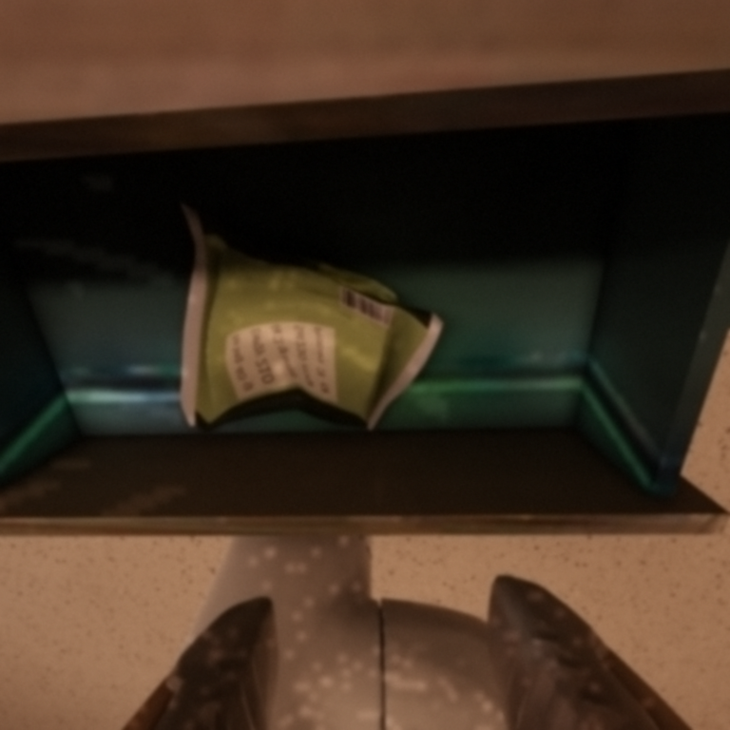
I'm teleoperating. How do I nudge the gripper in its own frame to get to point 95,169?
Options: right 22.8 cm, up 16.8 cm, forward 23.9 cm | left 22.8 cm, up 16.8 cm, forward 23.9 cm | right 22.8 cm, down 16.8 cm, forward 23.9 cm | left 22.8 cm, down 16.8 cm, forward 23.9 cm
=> left 22.8 cm, up 16.8 cm, forward 23.9 cm
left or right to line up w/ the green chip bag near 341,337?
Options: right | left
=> left
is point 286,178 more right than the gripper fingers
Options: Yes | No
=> No
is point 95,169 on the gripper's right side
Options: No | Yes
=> No
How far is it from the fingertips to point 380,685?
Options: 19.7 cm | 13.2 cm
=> 19.7 cm
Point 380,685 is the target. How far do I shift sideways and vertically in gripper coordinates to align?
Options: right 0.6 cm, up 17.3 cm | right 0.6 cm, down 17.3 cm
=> right 0.6 cm, down 17.3 cm
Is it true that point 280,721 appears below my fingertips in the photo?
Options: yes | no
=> yes
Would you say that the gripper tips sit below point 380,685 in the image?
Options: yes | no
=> no
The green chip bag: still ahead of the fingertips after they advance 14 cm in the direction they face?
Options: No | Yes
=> Yes
